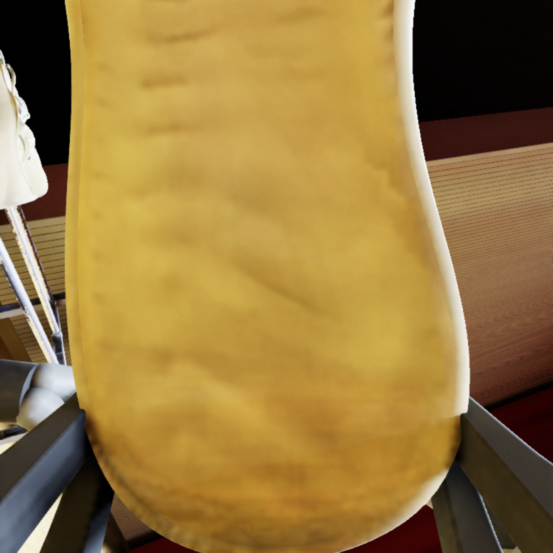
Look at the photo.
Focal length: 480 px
Say how far the grey metal shoe rack located at (19, 308) is from the surface at (371, 263). Use centimetres. No need to be exact.
78 centimeters
I'd like to know which is nearer the camera: the surface at (477, 524) or the grey metal shoe rack located at (19, 308).
the surface at (477, 524)
20 centimeters: is the surface at (371, 263) farther than that from the camera?
nope
So is the surface at (156, 430) further from the camera than 20 centimeters, would you say?
nope
Which has the lower depth value, the surface at (98, 450) or the surface at (405, 28)?
the surface at (98, 450)
Estimate depth: the surface at (177, 397). Use centimetres. No need to be exact.
9 centimeters
